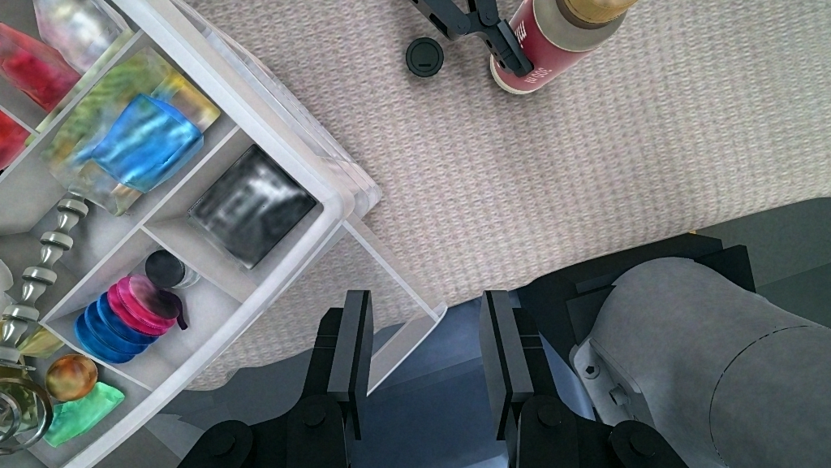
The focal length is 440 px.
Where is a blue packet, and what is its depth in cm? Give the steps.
Position in the image: (150, 117)
Endpoints: (75, 194), (183, 77)
Size in pixels = √((183 − 75)² + (194 − 77)²) = 159 px
True size ≈ 6.5 cm
Depth = focal length × true size ÷ size in pixels = 440 × 6.5 ÷ 159 = 18.0 cm
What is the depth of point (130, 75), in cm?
16.4
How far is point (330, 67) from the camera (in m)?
0.375
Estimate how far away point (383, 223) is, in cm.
39.5
